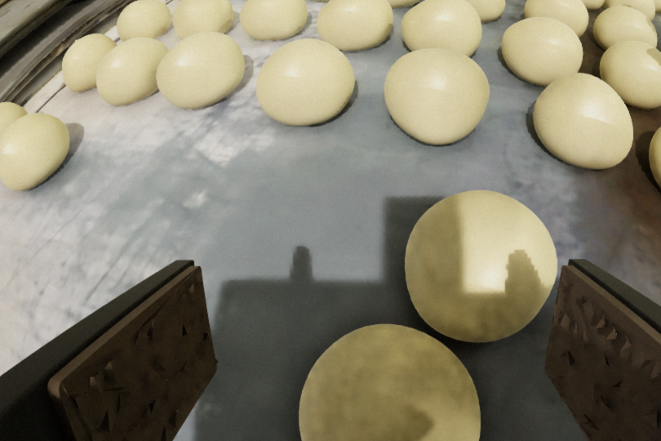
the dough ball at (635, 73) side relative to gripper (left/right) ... right
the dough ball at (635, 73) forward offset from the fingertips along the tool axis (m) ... 0.17
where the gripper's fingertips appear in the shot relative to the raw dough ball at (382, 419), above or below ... above
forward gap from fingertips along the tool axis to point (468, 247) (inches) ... 2
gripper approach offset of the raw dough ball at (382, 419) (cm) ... 1
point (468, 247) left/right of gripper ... right
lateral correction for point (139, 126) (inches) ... left 6
